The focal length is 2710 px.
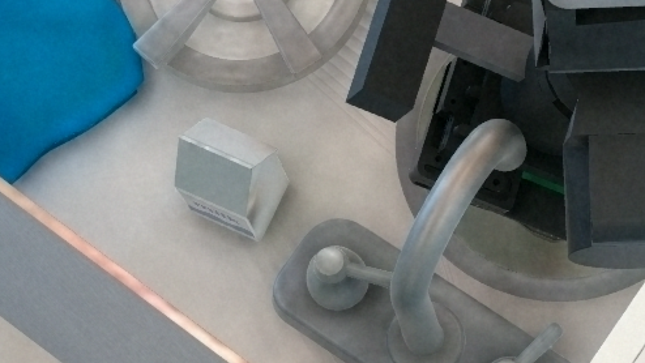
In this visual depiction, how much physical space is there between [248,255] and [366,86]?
0.519 feet

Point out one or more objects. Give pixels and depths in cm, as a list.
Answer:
- spout [494,136]: 118.0 cm
- milk carton [227,161]: 126.2 cm

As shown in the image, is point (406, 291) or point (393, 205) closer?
point (406, 291)

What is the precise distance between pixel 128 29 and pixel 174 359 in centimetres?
23.7

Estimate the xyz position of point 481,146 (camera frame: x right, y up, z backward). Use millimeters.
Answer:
(69, 15, -1173)

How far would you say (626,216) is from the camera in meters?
1.137

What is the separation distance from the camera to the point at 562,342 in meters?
1.307

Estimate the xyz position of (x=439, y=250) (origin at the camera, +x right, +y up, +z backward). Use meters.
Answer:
(0.050, -0.030, -1.168)

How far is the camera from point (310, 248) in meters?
1.317

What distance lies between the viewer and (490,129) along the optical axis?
3.880 ft

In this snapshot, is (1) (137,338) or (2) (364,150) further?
(2) (364,150)

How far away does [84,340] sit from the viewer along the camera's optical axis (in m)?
1.476

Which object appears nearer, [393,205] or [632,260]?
[632,260]

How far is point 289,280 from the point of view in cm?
131.4

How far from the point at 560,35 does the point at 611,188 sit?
0.076 meters

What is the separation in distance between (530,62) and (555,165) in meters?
0.059

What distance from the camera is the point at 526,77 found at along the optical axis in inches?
48.51

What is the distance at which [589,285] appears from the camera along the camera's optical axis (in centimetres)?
131.1
